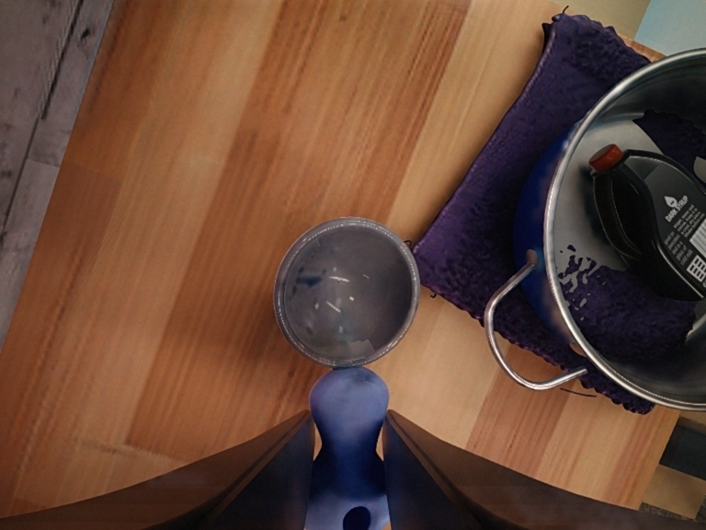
camera range to the silver metal pot @ 568,201 - 4.9 inches.
farther one between the spot at pixel 109,351 and the spot at pixel 307,451 - The spot at pixel 109,351.
farther target (the spot at pixel 199,453, the spot at pixel 360,272) - The spot at pixel 199,453.
